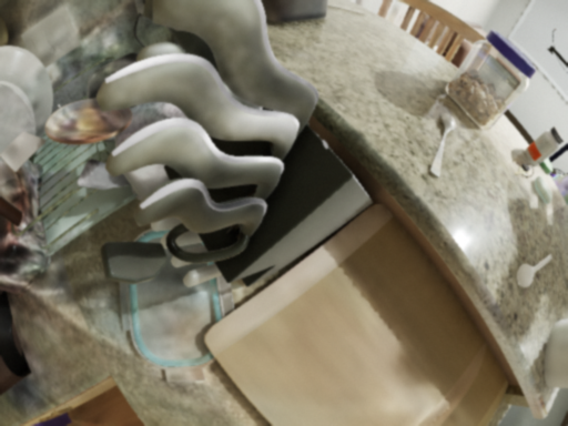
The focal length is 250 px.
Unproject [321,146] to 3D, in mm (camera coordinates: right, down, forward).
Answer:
(24, -42, 152)

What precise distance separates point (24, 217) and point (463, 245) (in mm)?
655

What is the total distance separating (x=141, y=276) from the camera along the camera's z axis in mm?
120

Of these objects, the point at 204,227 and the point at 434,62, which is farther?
the point at 434,62

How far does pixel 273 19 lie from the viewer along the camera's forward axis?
0.398 m

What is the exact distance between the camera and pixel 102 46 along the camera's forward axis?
36.0 centimetres

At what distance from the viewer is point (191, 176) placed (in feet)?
0.312

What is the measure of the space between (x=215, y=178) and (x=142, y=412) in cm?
35.7

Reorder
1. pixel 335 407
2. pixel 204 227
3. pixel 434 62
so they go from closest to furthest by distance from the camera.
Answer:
pixel 204 227, pixel 335 407, pixel 434 62

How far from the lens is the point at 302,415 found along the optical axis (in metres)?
0.235

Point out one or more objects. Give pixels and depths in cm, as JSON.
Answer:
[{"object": "cutting board", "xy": [355, 352], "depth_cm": 27.5}, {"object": "knife", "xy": [168, 143], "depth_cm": 7.2}, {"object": "clear snack jar", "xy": [486, 98], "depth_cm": 30.5}]

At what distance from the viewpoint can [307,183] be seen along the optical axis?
155 mm

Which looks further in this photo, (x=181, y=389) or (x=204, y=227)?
(x=181, y=389)

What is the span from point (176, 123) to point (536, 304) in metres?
0.495

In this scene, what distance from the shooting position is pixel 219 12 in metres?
0.056

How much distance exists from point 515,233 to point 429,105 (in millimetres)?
262

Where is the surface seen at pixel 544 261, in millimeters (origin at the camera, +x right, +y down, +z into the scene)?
(460, 85, 250)

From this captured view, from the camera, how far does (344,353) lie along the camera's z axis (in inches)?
10.77
